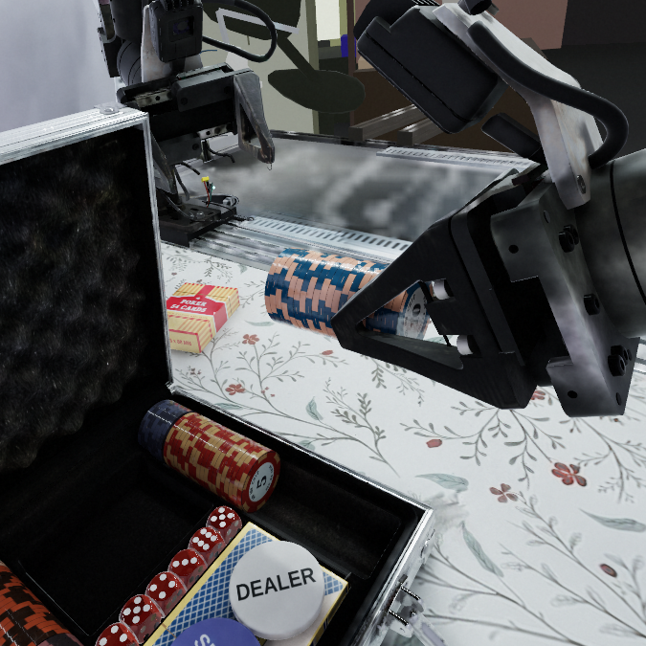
Question: Tell me if the point at 347,144 is farther away than the white dealer button seen at 269,575.
Answer: yep

Question: What's the range from the camera to the point at 89,506?
Answer: about 12.8 inches

Question: How far do you reckon the white dealer button seen at 269,575 is from the point at 354,222?
Answer: about 20.9 inches

Question: Given the point at 354,222 and the point at 381,497, return the one farther from the camera.
Answer: the point at 354,222

